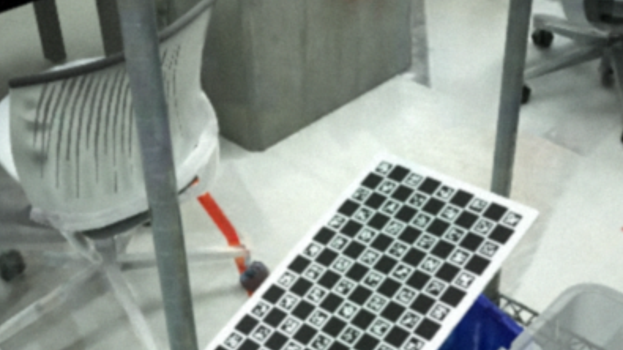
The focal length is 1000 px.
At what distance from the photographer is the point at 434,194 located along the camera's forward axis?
989 mm

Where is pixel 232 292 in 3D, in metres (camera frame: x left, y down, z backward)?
(0.191, 0.285, -2.440)

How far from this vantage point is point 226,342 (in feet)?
3.108

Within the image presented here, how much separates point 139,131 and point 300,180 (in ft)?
6.725

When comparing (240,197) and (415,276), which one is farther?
(240,197)

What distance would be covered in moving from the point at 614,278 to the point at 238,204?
100.3 centimetres

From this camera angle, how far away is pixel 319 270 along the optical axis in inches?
38.22

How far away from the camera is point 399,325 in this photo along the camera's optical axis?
89.6 centimetres

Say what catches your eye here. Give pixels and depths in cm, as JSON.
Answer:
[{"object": "checkerboard calibration board", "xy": [354, 342], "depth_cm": 89.9}]

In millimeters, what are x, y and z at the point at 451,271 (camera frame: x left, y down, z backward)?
(-129, 89, -917)

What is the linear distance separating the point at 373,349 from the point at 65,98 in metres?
0.940

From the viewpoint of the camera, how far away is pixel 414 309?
902 mm

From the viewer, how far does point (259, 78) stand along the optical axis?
2.795 m

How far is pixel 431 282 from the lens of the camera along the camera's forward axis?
0.916m

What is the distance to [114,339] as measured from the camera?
2321 mm

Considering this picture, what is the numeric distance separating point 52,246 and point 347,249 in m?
1.773

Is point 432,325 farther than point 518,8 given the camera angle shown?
No
